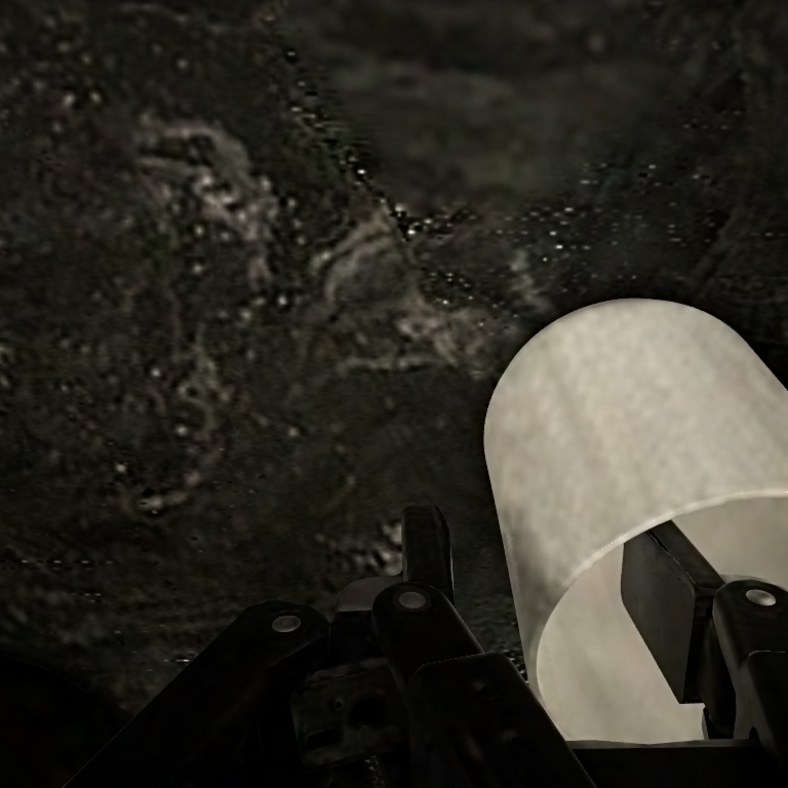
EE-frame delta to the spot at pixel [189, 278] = 8 cm left, 5 cm up and 6 cm forward
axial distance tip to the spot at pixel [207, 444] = 7 cm
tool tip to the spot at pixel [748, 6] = 13 cm
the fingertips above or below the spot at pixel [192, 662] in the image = Above
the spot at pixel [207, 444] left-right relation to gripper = Left
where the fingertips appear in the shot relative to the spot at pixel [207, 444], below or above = Below
